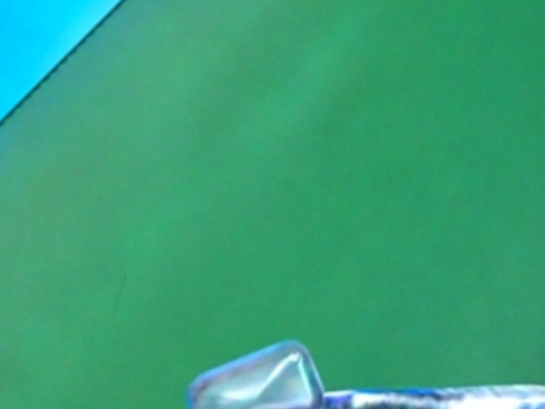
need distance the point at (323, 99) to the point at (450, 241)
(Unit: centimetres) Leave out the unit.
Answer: 4.3
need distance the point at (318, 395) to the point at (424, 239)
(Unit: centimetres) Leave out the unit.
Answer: 22.0
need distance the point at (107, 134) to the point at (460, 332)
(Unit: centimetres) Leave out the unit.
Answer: 8.6
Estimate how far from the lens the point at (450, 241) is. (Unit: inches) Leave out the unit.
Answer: 14.4
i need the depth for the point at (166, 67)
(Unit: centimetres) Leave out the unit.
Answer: 35.5
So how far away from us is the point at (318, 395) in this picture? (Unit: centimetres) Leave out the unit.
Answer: 14.5
